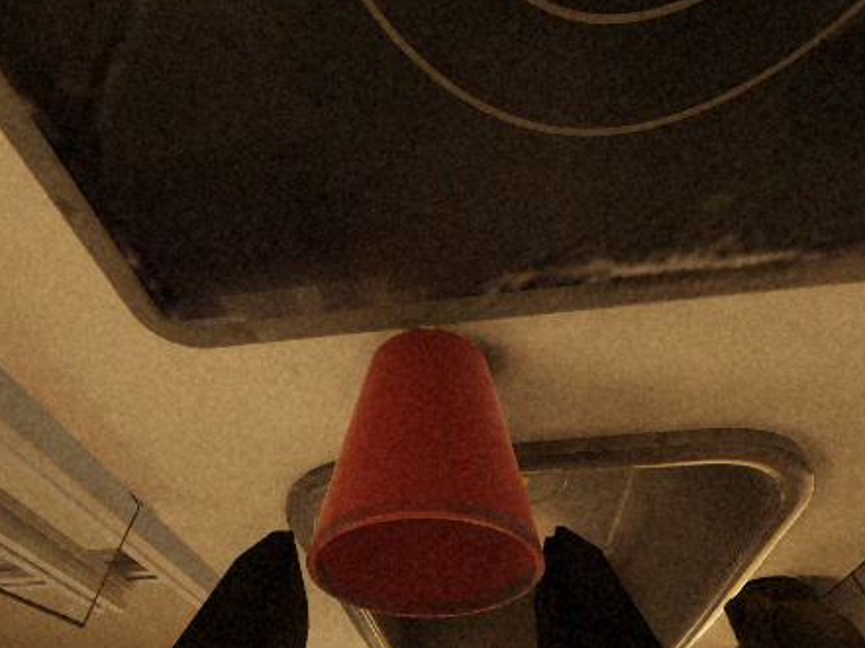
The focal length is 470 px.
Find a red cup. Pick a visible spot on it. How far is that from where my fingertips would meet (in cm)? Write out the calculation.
Where the fingertips would meet: at (422, 561), depth: about 10.4 cm
Red cup: at (399, 523), depth: about 11.0 cm
Ahead = object depth - fingertip depth = 11.0 - 10.4 = 0.6 cm
Right of the fingertips: about -0.6 cm
Down from the fingertips: about -0.6 cm
Straight-line distance = sqrt(ahead^2 + right^2 + down^2) = sqrt(0.6^2 + (-0.6)^2 + (-0.6)^2) = 1.0 cm
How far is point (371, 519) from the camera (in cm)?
7.1
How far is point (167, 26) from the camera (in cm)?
6.8
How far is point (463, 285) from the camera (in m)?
0.10
